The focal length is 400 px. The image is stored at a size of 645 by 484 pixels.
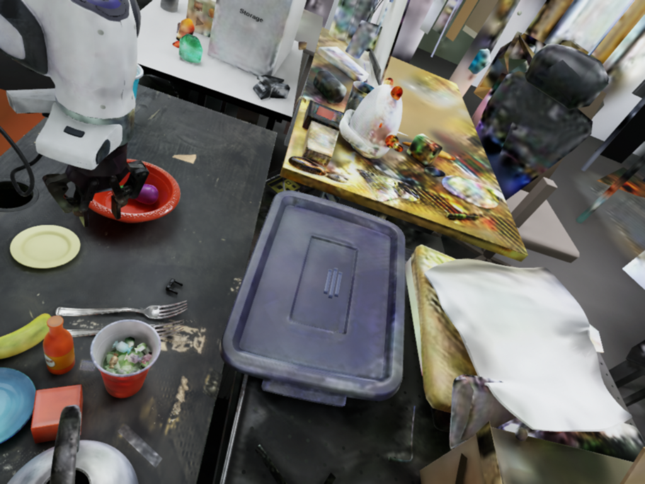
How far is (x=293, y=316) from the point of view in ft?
2.027

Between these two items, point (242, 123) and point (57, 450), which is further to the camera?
point (242, 123)

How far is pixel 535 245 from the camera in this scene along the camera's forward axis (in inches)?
75.89

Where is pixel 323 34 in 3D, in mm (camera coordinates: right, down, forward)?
(5, -992, 1924)

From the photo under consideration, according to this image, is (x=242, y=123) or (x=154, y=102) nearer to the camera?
(x=154, y=102)

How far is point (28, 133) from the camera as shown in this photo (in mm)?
830

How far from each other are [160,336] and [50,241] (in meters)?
0.260

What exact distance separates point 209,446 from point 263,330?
851 mm

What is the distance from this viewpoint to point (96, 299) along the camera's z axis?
637mm

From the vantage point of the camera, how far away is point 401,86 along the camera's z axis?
181.4cm

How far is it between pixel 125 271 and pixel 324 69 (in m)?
1.242

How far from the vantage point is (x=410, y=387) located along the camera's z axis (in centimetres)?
64.3

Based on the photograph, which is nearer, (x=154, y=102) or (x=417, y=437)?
(x=417, y=437)

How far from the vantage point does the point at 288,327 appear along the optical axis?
0.601 metres

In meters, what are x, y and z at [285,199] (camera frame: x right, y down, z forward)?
(-0.069, -0.080, 0.756)

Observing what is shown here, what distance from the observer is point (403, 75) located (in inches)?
76.10

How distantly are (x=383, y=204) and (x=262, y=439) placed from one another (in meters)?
0.721
